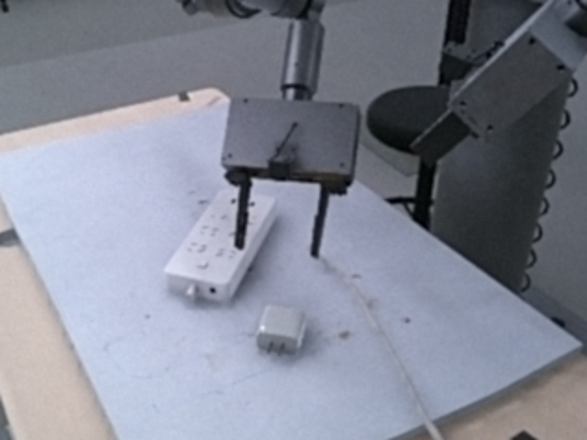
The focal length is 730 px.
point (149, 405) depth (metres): 0.753
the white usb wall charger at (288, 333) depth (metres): 0.815
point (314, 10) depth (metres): 0.864
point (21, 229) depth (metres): 1.015
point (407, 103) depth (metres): 1.800
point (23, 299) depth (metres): 0.913
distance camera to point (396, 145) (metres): 1.691
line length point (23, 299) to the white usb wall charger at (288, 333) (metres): 0.355
